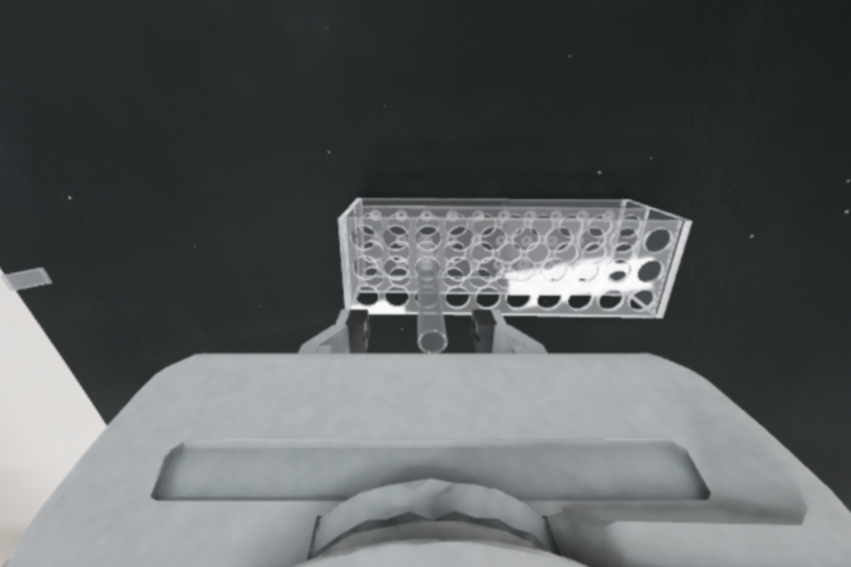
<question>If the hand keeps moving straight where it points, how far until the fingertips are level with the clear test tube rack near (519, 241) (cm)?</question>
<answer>10.0 cm along the approach axis.</answer>
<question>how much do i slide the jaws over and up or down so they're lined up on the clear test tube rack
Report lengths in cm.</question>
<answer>8.7 cm to the right and 0.9 cm up, then it's aligned.</answer>
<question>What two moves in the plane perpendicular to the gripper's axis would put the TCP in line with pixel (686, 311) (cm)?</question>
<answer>To center pixel (686, 311) on the tool axis, the gripper moves 28.2 cm to the right and 8.1 cm down.</answer>
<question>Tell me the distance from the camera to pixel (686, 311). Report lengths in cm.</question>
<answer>33.1 cm.</answer>
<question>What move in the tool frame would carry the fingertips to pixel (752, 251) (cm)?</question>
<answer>The hand-frame displacement from the fingertips to pixel (752, 251) is 32.6 cm to the right, 1.3 cm down and 13.2 cm forward.</answer>
